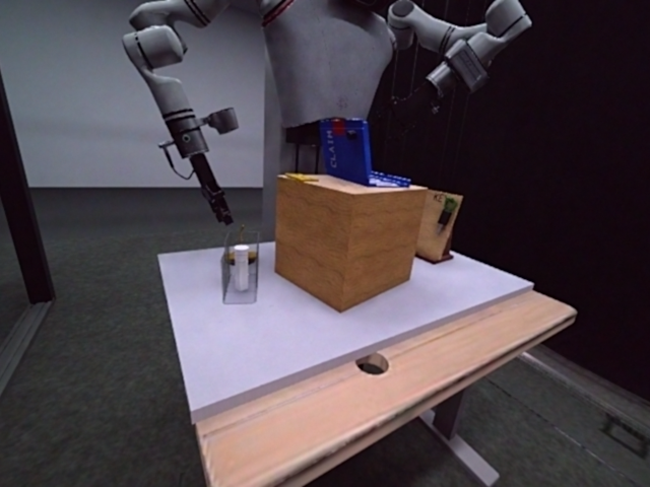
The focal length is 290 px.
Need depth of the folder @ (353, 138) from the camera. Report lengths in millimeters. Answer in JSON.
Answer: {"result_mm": 525}
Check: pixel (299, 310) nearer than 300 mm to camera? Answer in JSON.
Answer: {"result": false}
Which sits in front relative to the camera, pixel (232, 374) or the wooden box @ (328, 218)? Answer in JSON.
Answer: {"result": "pixel (232, 374)"}
